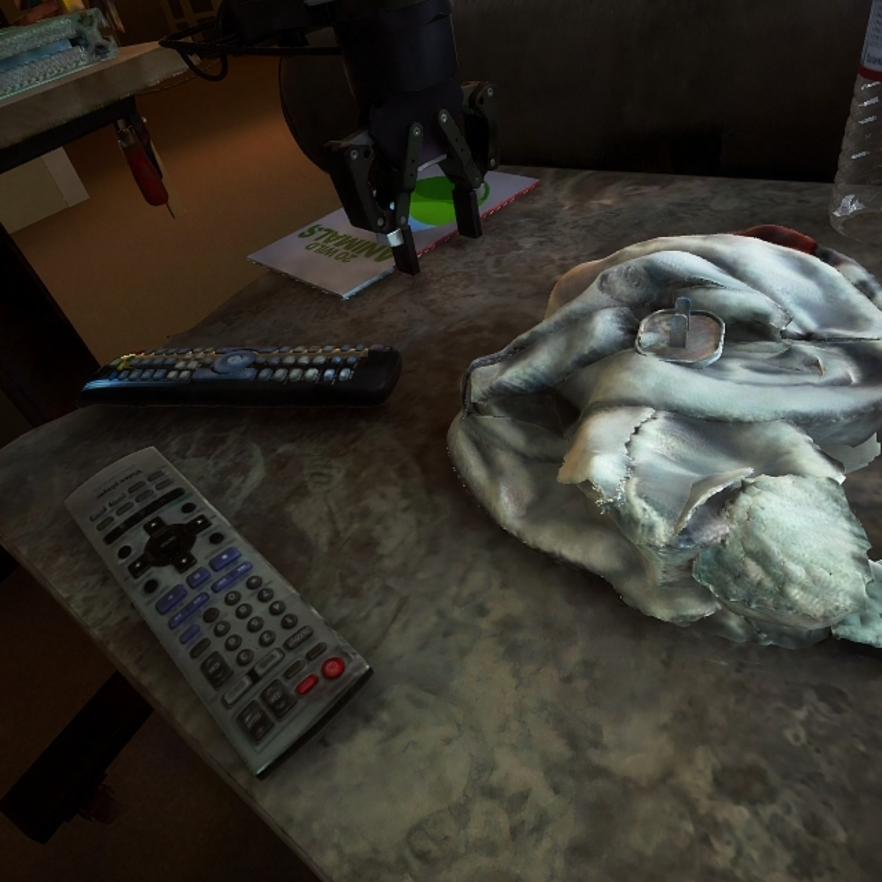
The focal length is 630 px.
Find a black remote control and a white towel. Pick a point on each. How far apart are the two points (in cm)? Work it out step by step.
Black remote control: pixel (379, 363), depth ~ 34.7 cm
White towel: pixel (662, 502), depth ~ 20.6 cm
Difference in the image plane ~ 12.4 cm
Depth difference = 34.7 - 20.6 = 14.1 cm
Total distance = sqrt(difference in the image plane**2 + depth difference**2) = sqrt(12.4**2 + 14.1**2) = 18.8 cm
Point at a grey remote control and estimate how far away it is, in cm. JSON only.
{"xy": [170, 538], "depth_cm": 28.0}
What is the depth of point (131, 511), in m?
0.298
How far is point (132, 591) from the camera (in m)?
0.267
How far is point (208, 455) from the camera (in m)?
0.363
